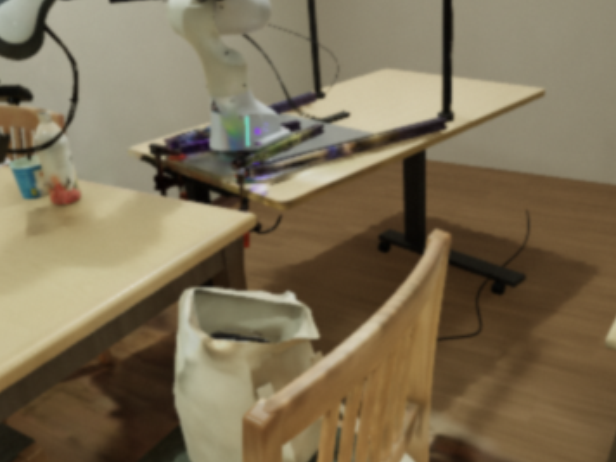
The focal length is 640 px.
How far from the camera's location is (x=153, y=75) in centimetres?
284.6

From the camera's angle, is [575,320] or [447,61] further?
[575,320]

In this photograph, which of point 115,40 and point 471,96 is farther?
point 115,40

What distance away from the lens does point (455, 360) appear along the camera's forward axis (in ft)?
6.770

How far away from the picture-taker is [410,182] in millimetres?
2560

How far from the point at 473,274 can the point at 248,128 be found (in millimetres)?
1290

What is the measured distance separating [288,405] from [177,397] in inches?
20.38

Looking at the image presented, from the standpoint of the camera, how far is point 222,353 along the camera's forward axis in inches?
39.94

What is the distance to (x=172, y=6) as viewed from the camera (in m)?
1.554

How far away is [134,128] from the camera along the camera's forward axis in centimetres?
280.0

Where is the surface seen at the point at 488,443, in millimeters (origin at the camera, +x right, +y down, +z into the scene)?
(491, 577, 1725)

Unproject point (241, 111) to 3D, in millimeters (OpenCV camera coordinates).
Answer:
(-167, -302, 1643)

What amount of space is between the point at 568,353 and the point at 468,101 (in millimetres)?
878

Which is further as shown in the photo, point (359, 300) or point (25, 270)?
point (359, 300)

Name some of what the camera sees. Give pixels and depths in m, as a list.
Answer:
- bottle [61,191]: 1.454 m

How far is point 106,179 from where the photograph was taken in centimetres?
271.4

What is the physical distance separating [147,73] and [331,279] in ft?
3.928

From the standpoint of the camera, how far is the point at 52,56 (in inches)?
94.89
